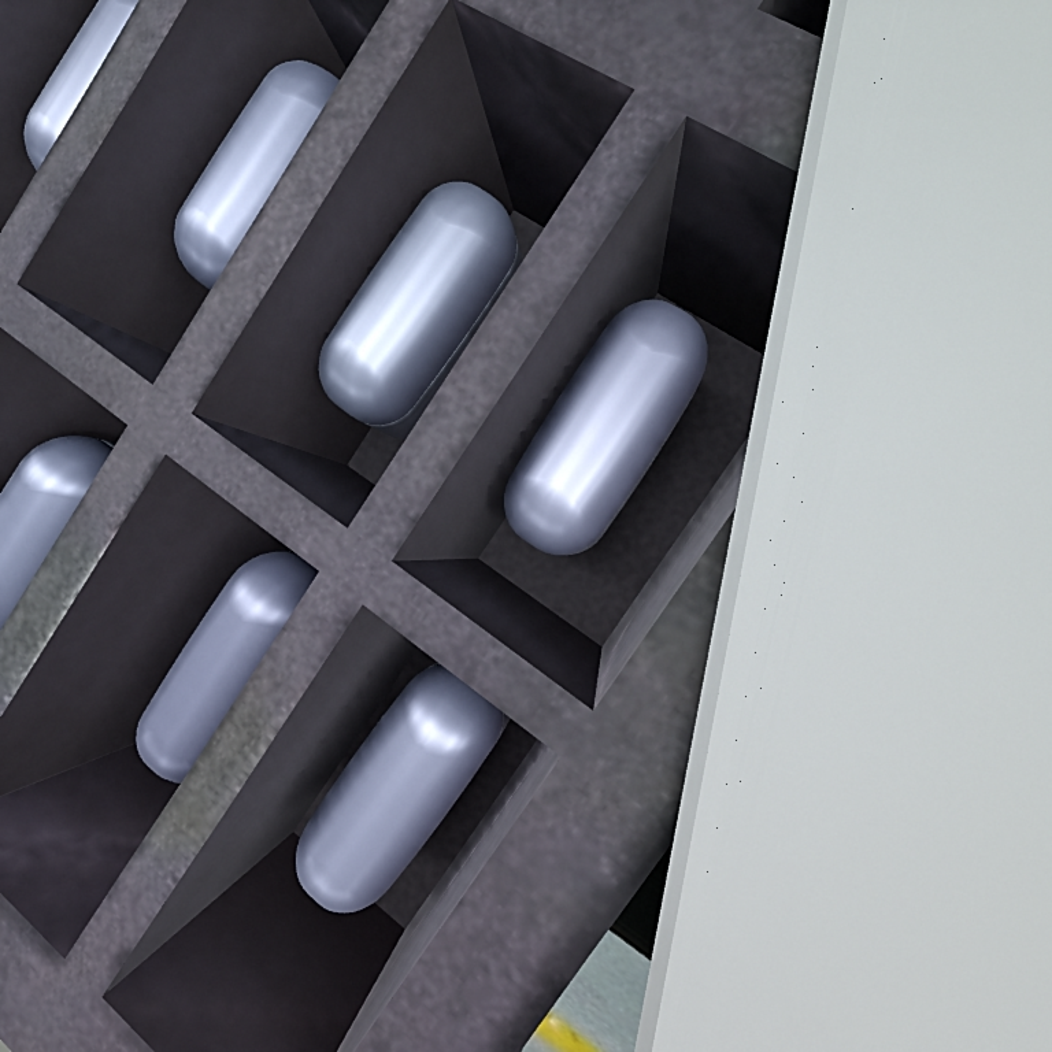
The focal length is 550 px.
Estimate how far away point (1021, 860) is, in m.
0.074
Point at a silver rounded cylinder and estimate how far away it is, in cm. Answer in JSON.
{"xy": [640, 386], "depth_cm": 10.7}
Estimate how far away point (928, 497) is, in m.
0.078
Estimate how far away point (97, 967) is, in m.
0.102
